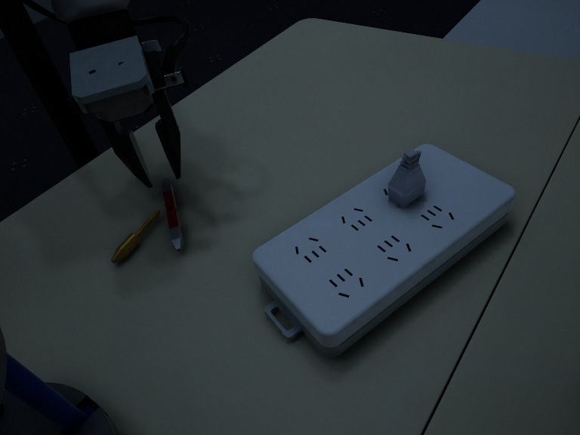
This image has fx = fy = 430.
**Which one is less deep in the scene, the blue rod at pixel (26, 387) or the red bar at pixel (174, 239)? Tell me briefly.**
The blue rod, it seems.

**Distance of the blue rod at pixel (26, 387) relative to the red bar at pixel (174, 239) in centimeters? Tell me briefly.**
It comes to 15.9 cm.

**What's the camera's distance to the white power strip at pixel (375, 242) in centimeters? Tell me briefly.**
Close to 28.9 cm.

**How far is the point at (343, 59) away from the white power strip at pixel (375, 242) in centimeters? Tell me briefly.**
The distance is about 33.2 cm.

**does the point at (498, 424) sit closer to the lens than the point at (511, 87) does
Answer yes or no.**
yes

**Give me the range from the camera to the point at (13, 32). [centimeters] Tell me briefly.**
Roughly 108.7 cm from the viewpoint.

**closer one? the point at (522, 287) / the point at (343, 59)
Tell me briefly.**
I'd say the point at (522, 287).

